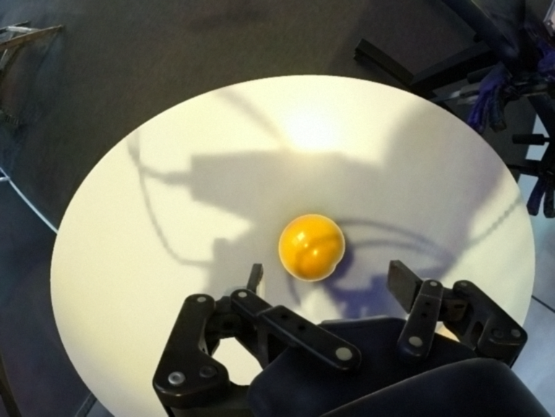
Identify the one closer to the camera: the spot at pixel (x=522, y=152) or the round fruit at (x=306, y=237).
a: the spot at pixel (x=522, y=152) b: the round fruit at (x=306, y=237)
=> b
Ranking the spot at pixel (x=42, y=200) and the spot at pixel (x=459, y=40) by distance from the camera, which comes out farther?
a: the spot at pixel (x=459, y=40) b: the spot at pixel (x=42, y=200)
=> b
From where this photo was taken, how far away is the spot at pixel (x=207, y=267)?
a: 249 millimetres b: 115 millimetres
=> a
